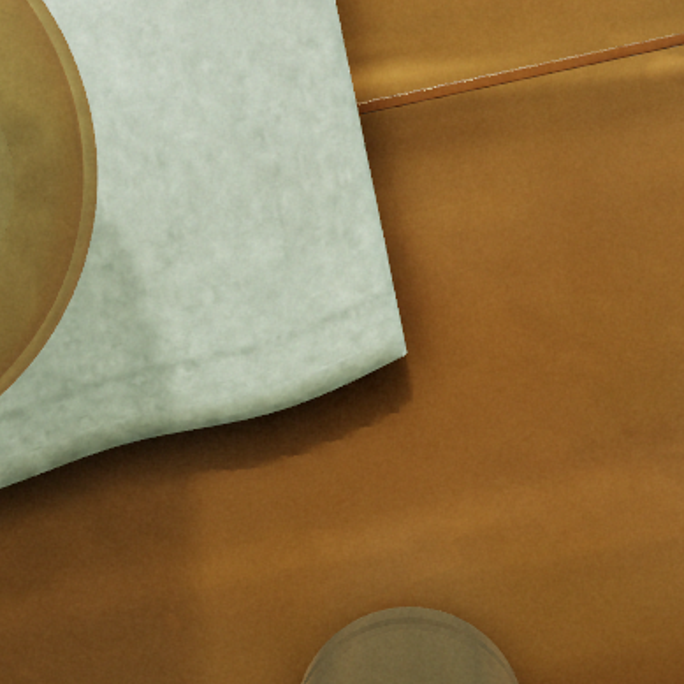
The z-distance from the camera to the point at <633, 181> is 24 cm.
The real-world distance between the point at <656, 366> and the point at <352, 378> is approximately 6 cm.
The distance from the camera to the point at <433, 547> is 25 cm.
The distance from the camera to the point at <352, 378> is 24 cm.
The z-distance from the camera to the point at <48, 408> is 24 cm.
